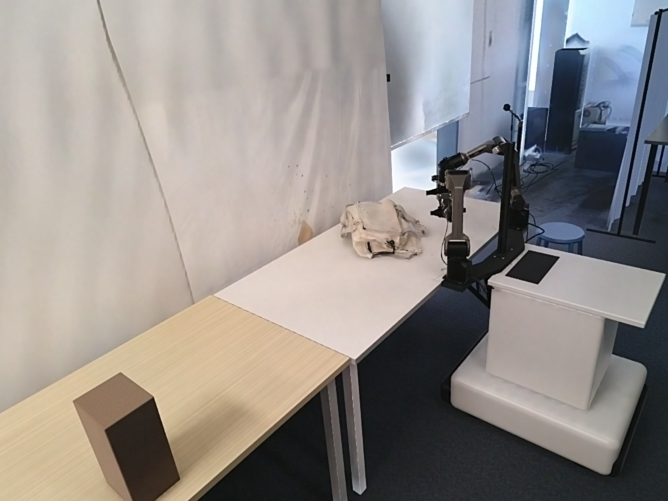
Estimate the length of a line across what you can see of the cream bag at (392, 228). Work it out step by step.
Physical span ≈ 42.2 cm
Endpoints: (341, 227), (425, 229)
Span in the image = sqrt((425 - 341)^2 + (229 - 227)^2) = 84 px
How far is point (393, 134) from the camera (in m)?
3.440
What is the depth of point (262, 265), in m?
2.274
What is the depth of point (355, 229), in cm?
223.3
